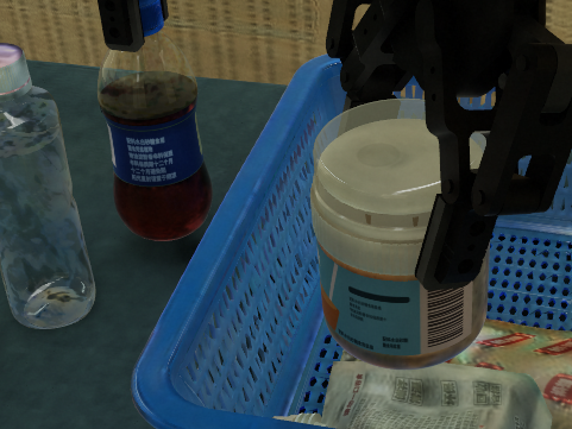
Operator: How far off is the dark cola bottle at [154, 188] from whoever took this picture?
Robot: 66.2 cm from the camera.
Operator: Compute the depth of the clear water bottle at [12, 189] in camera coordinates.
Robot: It's roughly 59.5 cm from the lens.
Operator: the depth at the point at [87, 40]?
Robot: About 167.6 cm from the camera.
